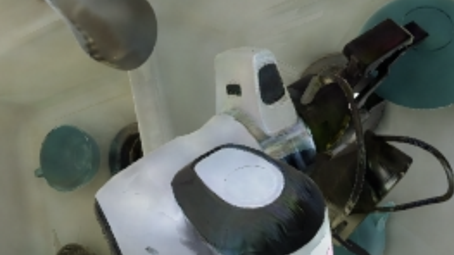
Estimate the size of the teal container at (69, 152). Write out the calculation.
Actual size ≈ 10.7 cm
Edge pixels: (53, 189), (84, 129)
Apparent size = √((84 − 53)² + (189 − 129)²) = 68 px
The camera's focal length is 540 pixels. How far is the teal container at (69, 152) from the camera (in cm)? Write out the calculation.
Depth = focal length × actual size ÷ apparent size = 540 × 10.7 ÷ 68 = 85.0 cm
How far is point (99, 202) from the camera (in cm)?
38.8
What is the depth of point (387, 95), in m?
0.577
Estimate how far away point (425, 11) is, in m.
0.568
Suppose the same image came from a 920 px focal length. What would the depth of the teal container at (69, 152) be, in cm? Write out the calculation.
Depth = focal length × actual size ÷ apparent size = 920 × 10.7 ÷ 68 = 144.8 cm
